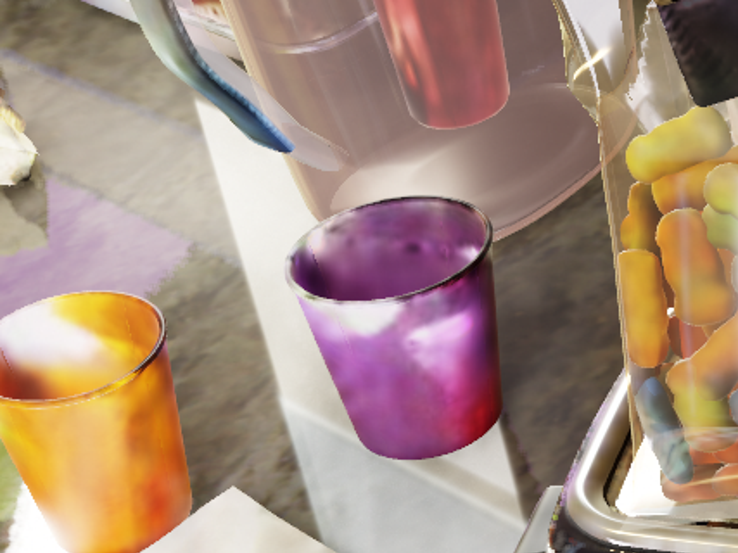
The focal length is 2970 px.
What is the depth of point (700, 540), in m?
0.798
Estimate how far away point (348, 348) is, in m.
1.152
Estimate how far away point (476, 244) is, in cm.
118.5
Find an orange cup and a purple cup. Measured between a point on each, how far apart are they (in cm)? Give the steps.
Orange cup: at (104, 491), depth: about 114.6 cm
Purple cup: at (417, 308), depth: about 113.5 cm
Difference in the image plane: about 14.0 cm
Depth difference = 114.6 - 113.5 = 1.1 cm
Straight-line distance = sqrt(difference in the image plane^2 + depth difference^2) = sqrt(14.0^2 + 1.1^2) = 14.0 cm
